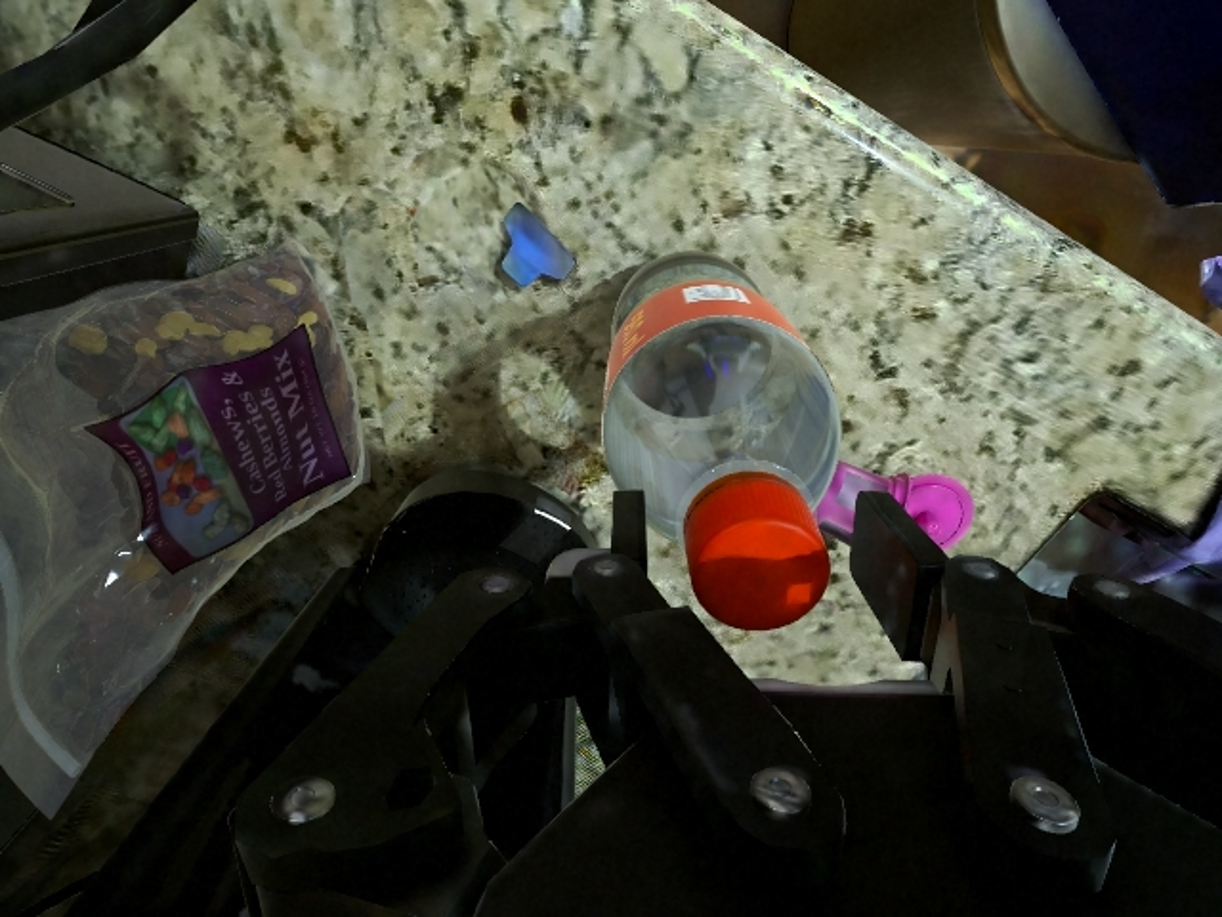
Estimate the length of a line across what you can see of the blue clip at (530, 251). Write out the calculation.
Physical size ≈ 2.7 cm
Endpoints: (508, 274), (549, 232)
Size in pixels = √((549 − 508)² + (274 − 232)²) = 59 px
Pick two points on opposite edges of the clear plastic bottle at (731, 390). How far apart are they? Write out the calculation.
Physical size ≈ 6.4 cm
Endpoints: (601, 423), (824, 368)
Size in pixels = √((824 − 601)² + (423 − 368)²) = 230 px
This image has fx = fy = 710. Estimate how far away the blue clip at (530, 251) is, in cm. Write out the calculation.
Distance = focal length × physical size / size in pixels = 710 × 2.7 / 59 = 32.5 cm
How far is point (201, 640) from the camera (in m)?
0.437
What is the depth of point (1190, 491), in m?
0.380
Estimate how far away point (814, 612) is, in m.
0.418
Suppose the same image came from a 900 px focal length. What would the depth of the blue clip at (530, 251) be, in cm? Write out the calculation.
Distance = focal length × physical size / size in pixels = 900 × 2.7 / 59 = 41.2 cm
